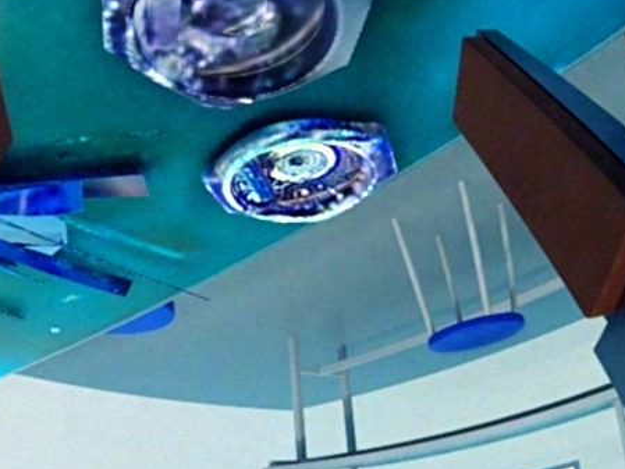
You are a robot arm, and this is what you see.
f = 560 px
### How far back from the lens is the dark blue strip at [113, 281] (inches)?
9.2in

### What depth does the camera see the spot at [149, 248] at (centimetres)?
21.6cm

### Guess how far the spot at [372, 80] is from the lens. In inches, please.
5.6in

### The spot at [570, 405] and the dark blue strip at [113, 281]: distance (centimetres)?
187.6cm

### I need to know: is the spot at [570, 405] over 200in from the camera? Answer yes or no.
no

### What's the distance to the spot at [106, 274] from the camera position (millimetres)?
230mm

